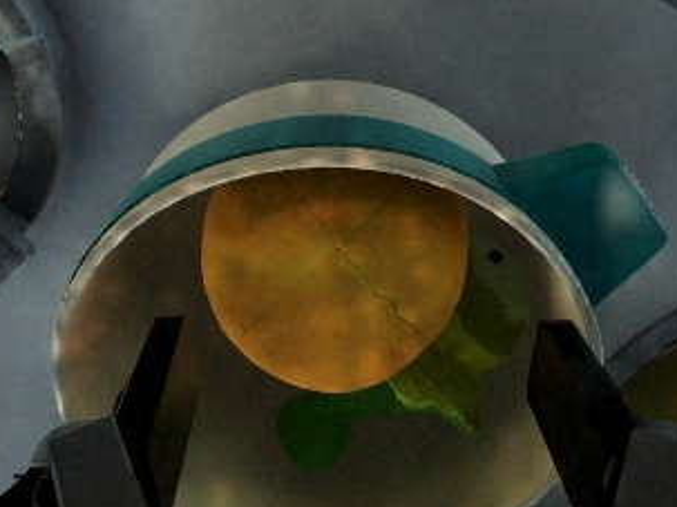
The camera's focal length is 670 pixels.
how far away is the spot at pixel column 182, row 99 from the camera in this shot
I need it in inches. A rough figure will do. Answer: about 8 in
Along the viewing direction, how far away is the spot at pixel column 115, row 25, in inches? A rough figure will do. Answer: about 8 in
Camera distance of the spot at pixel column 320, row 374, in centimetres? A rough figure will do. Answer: about 14 cm
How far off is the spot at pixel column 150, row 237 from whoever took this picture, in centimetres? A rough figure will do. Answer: about 19 cm
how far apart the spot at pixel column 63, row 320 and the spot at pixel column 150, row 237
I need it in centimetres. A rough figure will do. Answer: about 6 cm
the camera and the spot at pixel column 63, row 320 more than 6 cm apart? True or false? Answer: true
